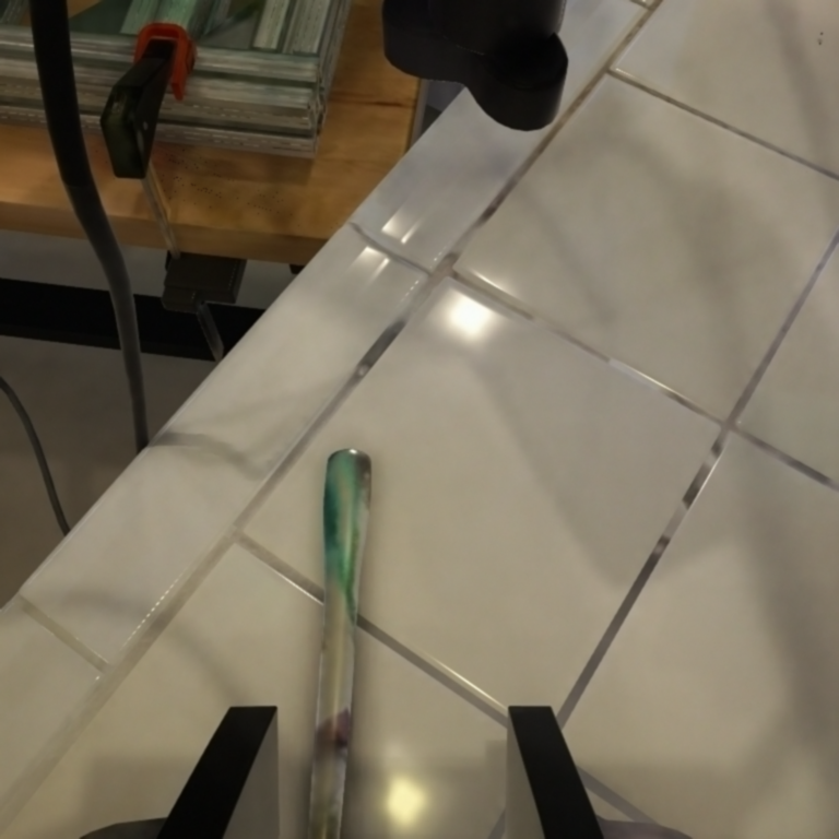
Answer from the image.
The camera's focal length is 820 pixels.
the metal utensil side relative to gripper (left/right): Left.
claw tip to the point at (x=10, y=394) distance: 42 cm.
fingertip plane to the metal utensil: 12 cm.
approach-axis distance from the gripper tips to the point at (x=802, y=511): 12 cm.
fingertip-to-point at (x=680, y=114) displacement: Right by 10 cm, up by 15 cm and forward by 20 cm.
the point at (x=802, y=511) lateral position vs fingertips: Right by 12 cm.
